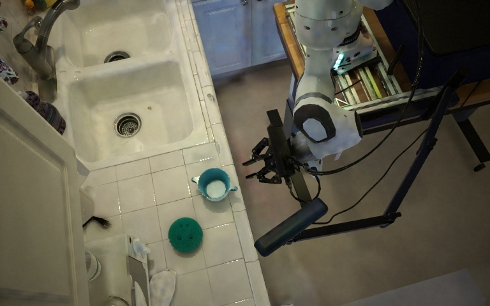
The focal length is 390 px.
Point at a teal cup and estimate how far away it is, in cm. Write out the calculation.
Pixel: (208, 184)
Edges: (204, 170), (224, 197)
Size in the image = sqrt((224 - 204)**2 + (197 - 170)**2) = 34 px
Physical size ~ 10.2 cm
Depth = focal length * physical size / size in the image = 390 * 10.2 / 34 = 117.0 cm
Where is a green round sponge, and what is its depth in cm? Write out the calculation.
Pixel: (177, 230)
Edges: (172, 222), (198, 247)
Size in the image = sqrt((198 - 172)**2 + (247 - 222)**2) = 36 px
Physical size ~ 10.6 cm
Depth = focal length * physical size / size in the image = 390 * 10.6 / 36 = 114.8 cm
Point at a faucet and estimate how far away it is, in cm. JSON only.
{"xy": [42, 65], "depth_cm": 133.3}
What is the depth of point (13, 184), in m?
0.499
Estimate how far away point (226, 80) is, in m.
2.468
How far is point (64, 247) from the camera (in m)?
0.600
